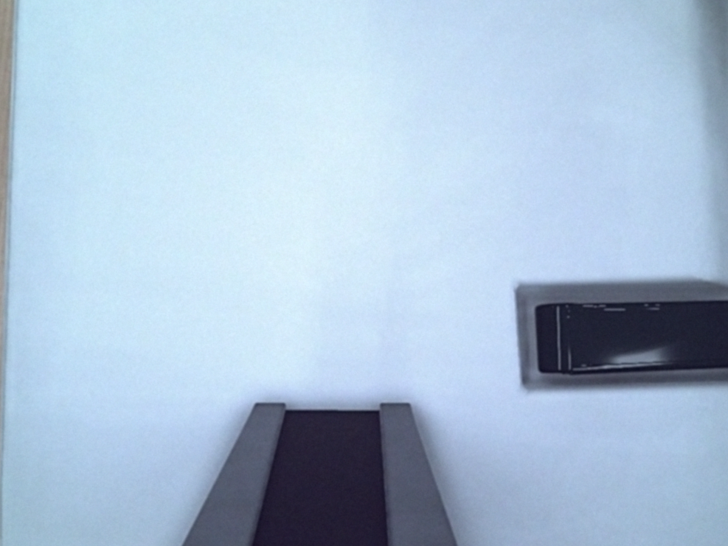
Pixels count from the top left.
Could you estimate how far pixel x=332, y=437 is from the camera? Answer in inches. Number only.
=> 3.7
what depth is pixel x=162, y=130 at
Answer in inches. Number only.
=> 4.3
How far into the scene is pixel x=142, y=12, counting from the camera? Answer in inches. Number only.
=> 4.4
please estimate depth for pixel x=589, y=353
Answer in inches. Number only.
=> 4.2
